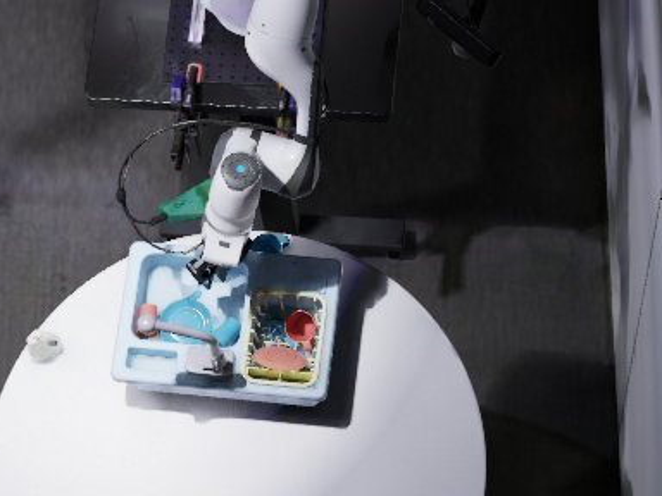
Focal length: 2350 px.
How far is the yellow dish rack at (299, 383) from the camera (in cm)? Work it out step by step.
Real size: about 18.1 cm
Edge pixels: (277, 387), (290, 291)
Apparent size = sqrt((290 - 277)^2 + (387 - 291)^2) = 97 px
Depth = focal length * real size / apparent size = 2350 * 18.1 / 97 = 438.5 cm
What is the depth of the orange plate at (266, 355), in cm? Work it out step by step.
Real size: about 9.4 cm
Edge pixels: (255, 359), (306, 359)
Apparent size = 306 - 255 = 51 px
Depth = focal length * real size / apparent size = 2350 * 9.4 / 51 = 433.1 cm
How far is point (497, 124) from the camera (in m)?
5.572
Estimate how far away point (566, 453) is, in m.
5.255
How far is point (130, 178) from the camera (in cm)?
562.6
